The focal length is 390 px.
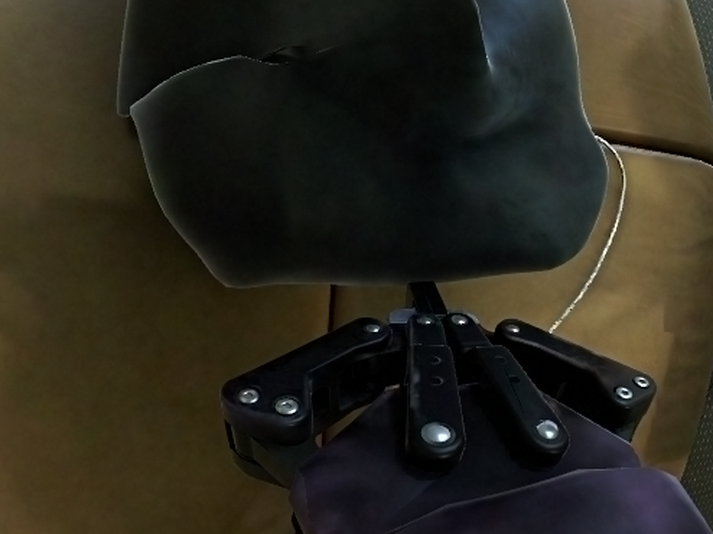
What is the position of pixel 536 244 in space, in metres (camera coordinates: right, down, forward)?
(0.074, -0.009, 0.146)

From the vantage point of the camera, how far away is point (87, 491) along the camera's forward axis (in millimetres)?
109

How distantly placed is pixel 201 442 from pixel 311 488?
13.2 centimetres

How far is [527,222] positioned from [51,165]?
0.174 metres

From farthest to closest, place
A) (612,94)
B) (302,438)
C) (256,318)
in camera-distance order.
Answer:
1. (612,94)
2. (256,318)
3. (302,438)

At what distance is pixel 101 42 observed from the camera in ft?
0.341

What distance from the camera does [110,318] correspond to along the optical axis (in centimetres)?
12.2

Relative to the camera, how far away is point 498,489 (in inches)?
2.56

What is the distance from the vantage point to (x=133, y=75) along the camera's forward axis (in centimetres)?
8.7

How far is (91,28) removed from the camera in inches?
3.89

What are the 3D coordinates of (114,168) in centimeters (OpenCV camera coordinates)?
(-8.8, -3.5, 11.8)

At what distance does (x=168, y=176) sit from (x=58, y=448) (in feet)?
0.361

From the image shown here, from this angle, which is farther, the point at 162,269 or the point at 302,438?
the point at 162,269

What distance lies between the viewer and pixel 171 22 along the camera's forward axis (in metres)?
0.078

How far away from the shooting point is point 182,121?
73mm

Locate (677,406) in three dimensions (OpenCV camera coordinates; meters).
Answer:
(0.382, 0.174, 0.329)

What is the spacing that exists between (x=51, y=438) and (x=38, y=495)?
0.026m

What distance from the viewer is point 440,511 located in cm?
4.3

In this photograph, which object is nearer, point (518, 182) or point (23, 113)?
point (23, 113)

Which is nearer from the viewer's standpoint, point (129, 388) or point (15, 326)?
point (15, 326)

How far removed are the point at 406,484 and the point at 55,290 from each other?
0.120 meters

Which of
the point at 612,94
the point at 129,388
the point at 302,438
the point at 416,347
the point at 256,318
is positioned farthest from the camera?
the point at 612,94

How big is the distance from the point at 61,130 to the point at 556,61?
175 millimetres
